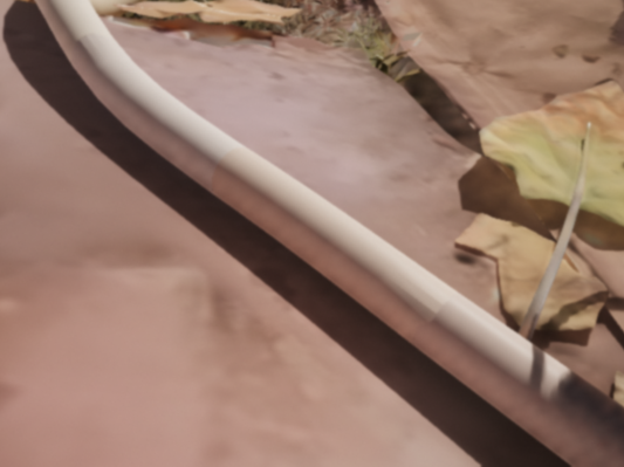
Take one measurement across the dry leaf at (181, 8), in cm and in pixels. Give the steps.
Physical size ≈ 14.2 cm
Edges: (113, 5), (295, 13)
Size in the image = sqrt((295 - 113)^2 + (13 - 5)^2) = 182 px
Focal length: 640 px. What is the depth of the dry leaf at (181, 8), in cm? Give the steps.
Depth = focal length * physical size / size in the image = 640 * 14.2 / 182 = 49.9 cm
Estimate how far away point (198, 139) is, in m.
0.309
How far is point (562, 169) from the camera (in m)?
0.374
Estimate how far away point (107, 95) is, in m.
0.339
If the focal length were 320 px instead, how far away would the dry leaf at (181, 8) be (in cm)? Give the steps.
Depth = focal length * physical size / size in the image = 320 * 14.2 / 182 = 25.0 cm
